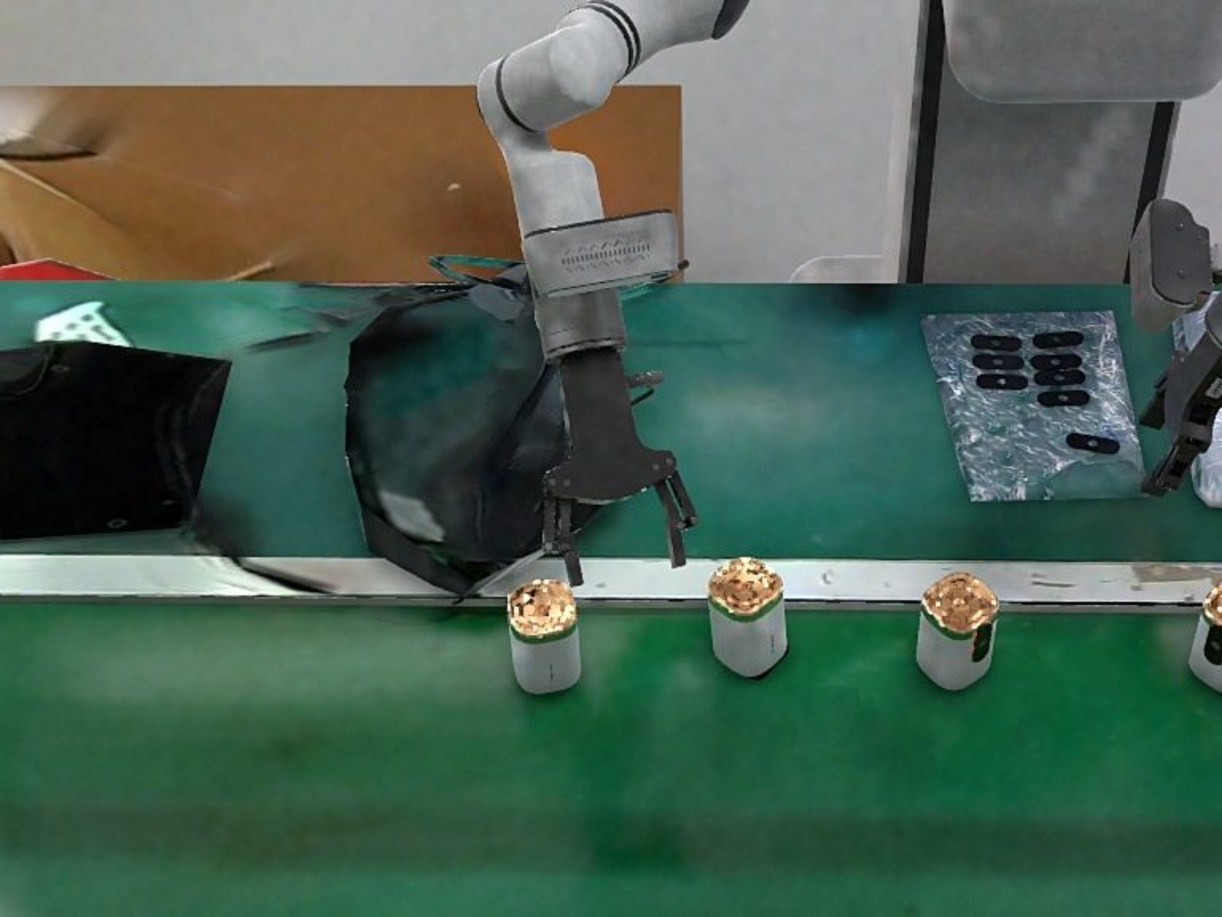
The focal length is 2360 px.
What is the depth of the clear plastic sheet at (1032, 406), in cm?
196.0
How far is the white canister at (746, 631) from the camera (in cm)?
178.5
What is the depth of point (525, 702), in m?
1.751
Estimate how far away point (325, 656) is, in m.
1.784
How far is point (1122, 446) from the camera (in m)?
1.875
